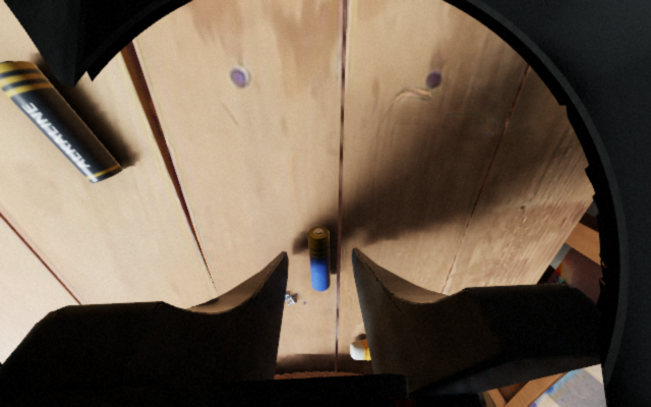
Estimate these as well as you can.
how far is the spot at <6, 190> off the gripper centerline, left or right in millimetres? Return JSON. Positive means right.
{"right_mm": -163}
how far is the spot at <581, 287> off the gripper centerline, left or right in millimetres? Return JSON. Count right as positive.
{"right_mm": 351}
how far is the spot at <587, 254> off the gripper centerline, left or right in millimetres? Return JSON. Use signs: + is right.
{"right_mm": 344}
